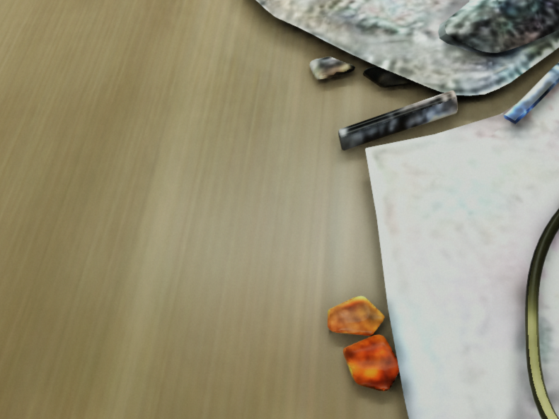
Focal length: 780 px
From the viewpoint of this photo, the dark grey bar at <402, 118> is 37.4 cm away.
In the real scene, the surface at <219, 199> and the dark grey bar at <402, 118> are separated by 9.6 cm, point to point.
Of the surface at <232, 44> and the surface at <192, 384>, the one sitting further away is the surface at <232, 44>.
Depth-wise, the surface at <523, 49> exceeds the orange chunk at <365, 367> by 8.5 cm.
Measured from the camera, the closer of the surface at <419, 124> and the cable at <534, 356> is the cable at <534, 356>.
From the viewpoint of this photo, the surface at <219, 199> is 37.6 cm away.
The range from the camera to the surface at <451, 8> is 41.1 cm.
